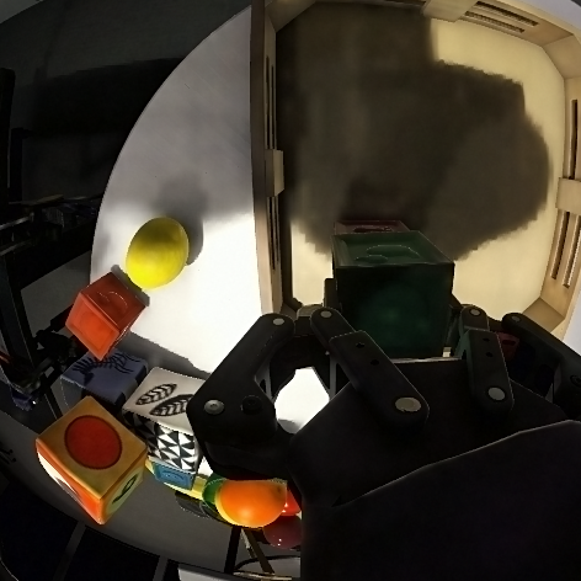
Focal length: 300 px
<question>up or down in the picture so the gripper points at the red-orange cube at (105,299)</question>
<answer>down</answer>
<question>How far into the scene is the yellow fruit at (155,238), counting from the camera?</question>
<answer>20.0 centimeters</answer>
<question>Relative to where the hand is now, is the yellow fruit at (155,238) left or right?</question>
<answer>left</answer>
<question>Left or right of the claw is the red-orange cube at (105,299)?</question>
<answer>left</answer>
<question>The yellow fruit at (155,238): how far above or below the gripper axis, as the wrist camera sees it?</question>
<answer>2.2 centimeters up</answer>
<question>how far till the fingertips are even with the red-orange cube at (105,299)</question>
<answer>5.4 centimeters</answer>
